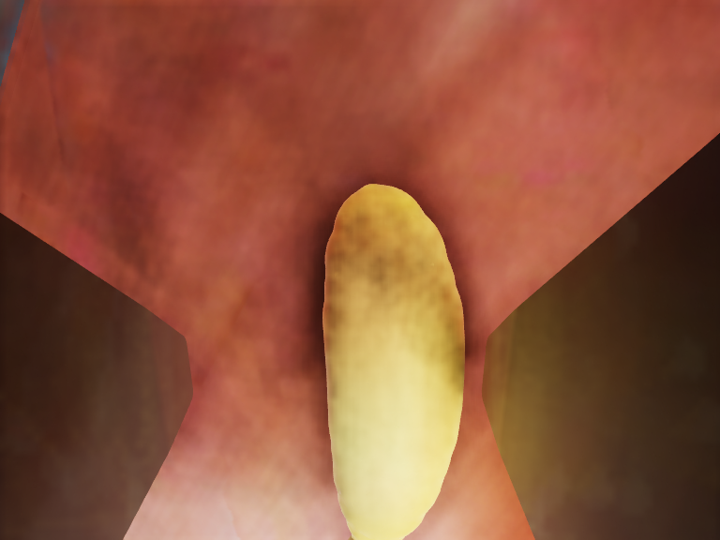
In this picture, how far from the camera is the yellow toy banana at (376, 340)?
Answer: 8.5 centimetres
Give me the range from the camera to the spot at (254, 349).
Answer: 11.5 centimetres
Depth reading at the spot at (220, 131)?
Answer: 10.6 centimetres
